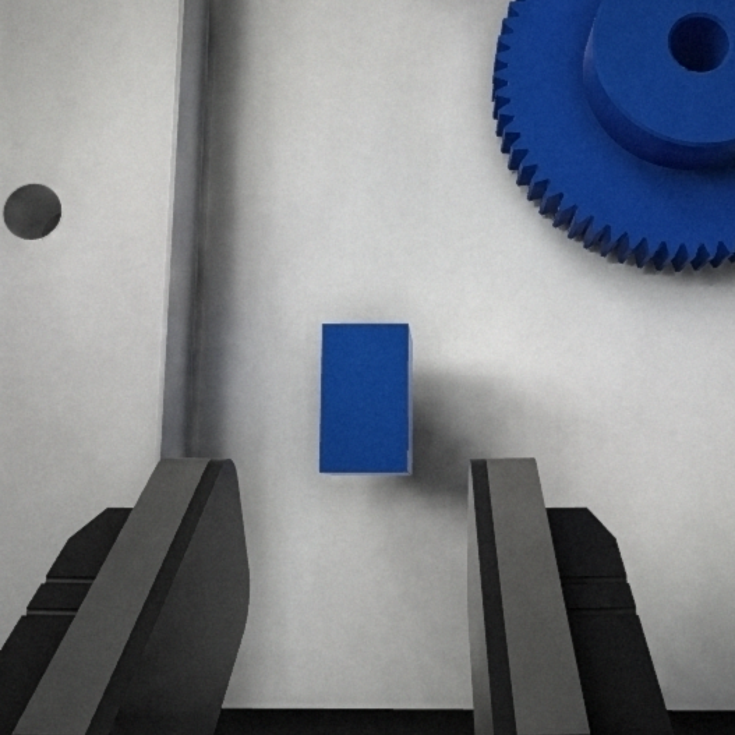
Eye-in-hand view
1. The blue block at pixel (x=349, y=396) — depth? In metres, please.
0.129 metres
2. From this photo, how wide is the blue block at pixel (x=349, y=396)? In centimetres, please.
1.3 centimetres
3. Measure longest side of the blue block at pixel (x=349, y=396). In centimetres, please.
2.1 centimetres
